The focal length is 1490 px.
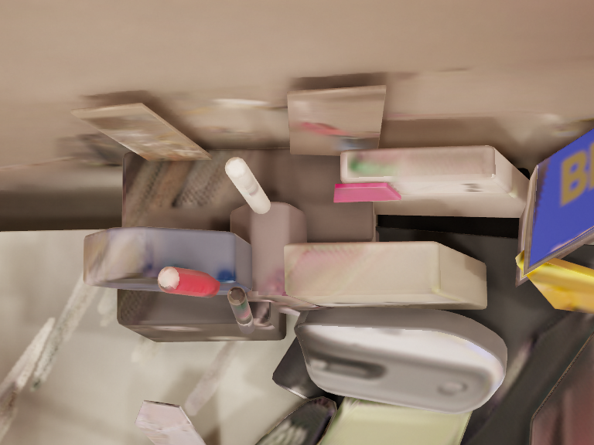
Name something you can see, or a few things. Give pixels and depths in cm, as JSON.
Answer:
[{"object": "blue-grey pouch", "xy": [215, 270], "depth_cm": 57.7}, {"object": "cream box", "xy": [390, 269], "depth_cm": 61.6}]

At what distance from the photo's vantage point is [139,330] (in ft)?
2.157

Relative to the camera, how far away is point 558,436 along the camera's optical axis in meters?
0.666

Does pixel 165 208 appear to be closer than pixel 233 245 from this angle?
No

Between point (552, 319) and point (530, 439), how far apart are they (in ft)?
0.185

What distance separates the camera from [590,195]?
613 mm

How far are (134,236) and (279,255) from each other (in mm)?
74

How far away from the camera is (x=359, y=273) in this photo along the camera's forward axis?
2.022 ft

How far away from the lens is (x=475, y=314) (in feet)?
2.259

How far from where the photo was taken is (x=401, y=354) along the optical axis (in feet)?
2.130

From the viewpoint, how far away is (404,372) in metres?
0.653

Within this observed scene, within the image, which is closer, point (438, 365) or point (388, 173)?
point (388, 173)

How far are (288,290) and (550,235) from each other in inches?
4.33

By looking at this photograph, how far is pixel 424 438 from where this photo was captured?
0.669 m

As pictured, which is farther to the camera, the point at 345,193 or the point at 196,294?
the point at 345,193

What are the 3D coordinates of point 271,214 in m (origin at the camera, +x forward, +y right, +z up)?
(0.619, -0.010, 0.003)

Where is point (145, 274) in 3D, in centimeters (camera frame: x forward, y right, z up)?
(56.5, -5.8, -2.0)

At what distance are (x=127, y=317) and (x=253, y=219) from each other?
0.232ft
